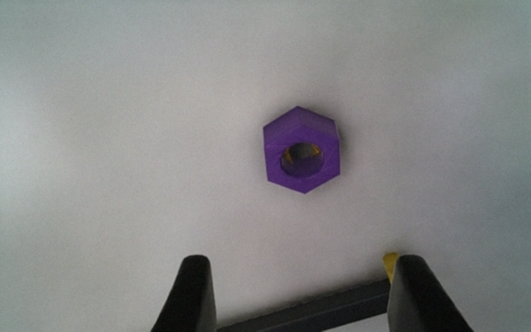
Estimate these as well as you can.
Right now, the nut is 4.6 cm from the gripper tips.
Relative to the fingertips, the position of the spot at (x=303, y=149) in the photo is higher.
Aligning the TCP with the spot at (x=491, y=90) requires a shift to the right.
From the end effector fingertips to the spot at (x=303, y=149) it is 5.5 cm.
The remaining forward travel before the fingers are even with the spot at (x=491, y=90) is 5.7 cm.
